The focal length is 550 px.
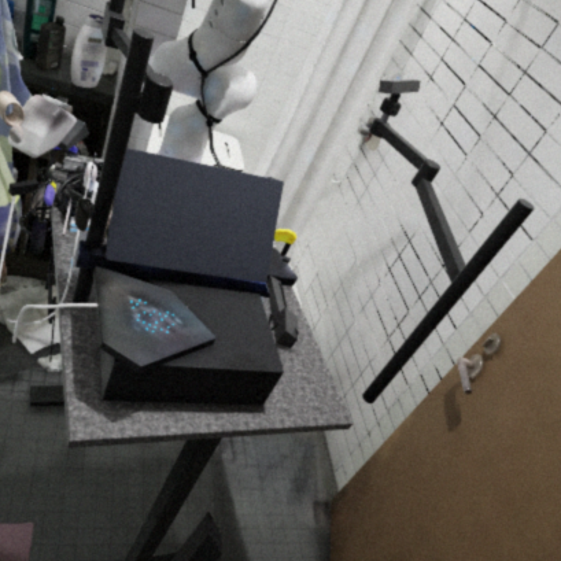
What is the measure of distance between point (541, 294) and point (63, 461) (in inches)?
62.36

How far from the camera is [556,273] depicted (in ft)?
4.48

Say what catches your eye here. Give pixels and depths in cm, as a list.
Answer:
- dark green shower gel bottle (44,14): 178.0 cm
- white lotion bottle (85,73): 183.7 cm

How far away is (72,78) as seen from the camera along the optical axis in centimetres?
183.7

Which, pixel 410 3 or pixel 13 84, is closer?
pixel 13 84

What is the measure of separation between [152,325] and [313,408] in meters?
0.41

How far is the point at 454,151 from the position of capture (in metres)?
1.93

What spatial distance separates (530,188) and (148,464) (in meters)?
1.55

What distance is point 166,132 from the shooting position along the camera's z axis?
143.8 centimetres

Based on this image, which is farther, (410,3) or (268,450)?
(268,450)

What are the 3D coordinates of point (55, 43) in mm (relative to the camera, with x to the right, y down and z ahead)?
(-717, -754, 1801)

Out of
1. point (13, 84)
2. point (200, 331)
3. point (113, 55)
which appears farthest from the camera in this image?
point (113, 55)

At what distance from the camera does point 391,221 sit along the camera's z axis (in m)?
2.21

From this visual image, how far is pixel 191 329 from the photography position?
41.72 inches

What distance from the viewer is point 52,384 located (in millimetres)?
2069

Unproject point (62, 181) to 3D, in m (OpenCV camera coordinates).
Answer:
(-0.562, -0.253, 1.443)

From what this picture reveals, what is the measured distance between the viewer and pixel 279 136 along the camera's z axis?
2.08m

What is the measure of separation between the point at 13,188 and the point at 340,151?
118.8cm
